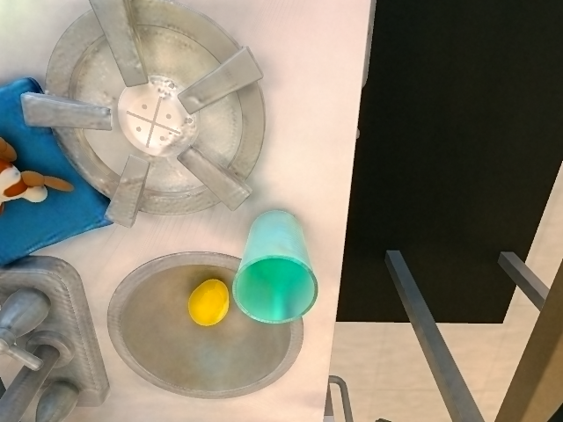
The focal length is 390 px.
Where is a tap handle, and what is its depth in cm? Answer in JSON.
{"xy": [57, 409], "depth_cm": 31.3}
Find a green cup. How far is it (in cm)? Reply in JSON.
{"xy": [284, 287], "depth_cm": 25.3}
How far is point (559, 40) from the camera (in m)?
0.682
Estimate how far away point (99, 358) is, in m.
0.336
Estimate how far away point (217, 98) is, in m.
0.216
